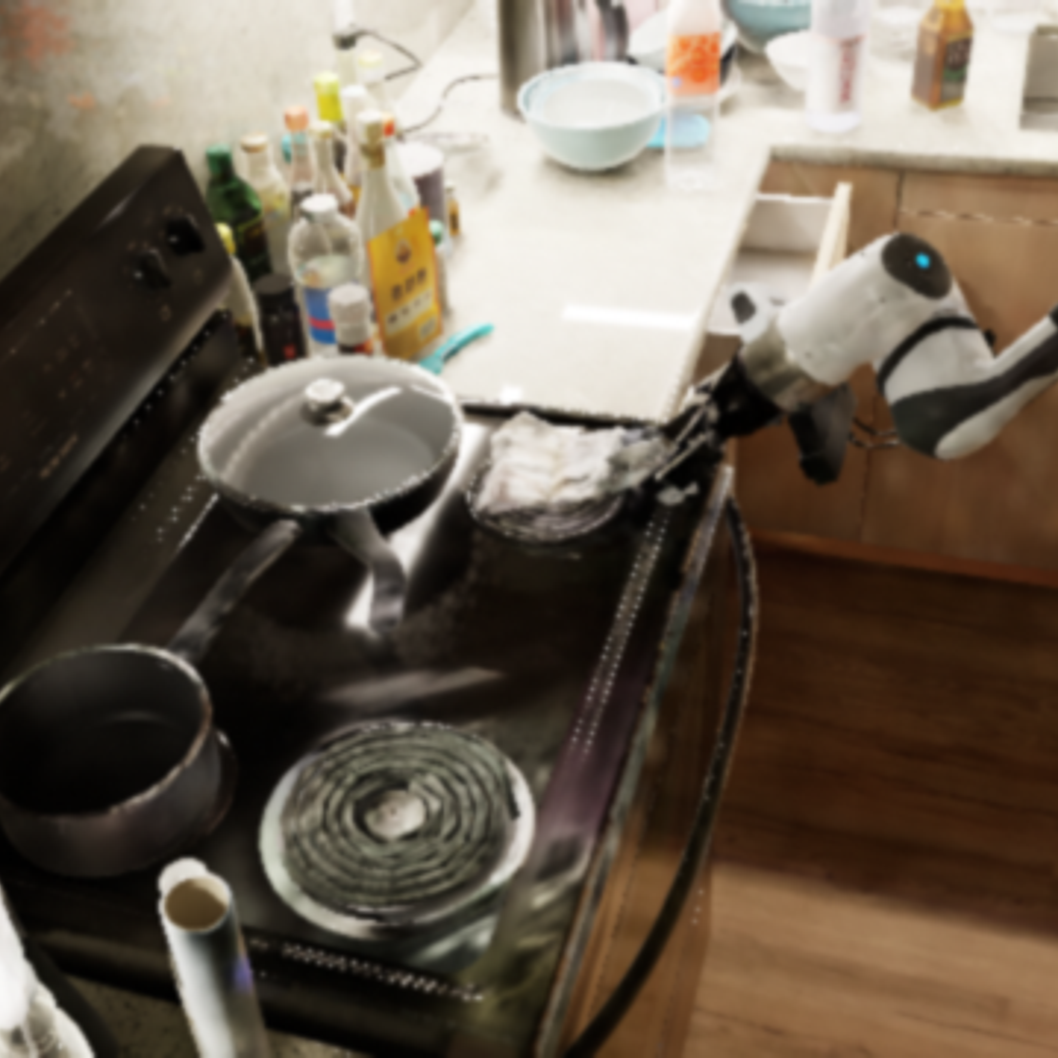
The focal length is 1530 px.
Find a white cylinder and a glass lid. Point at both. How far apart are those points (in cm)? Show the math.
White cylinder: at (224, 1035), depth ~ 98.6 cm
Glass lid: at (345, 421), depth ~ 153.1 cm
Difference across the image ~ 43.8 cm
Depth difference = 153.1 - 98.6 = 54.5 cm
Straight-line distance = sqrt(difference across the image**2 + depth difference**2) = sqrt(43.8**2 + 54.5**2) = 69.9 cm
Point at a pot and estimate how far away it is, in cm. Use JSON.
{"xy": [133, 745], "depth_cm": 133.7}
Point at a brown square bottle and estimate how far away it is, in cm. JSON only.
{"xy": [933, 89], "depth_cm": 222.7}
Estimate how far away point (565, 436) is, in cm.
160.7
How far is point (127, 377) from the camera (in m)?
1.524
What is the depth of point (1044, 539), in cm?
253.2
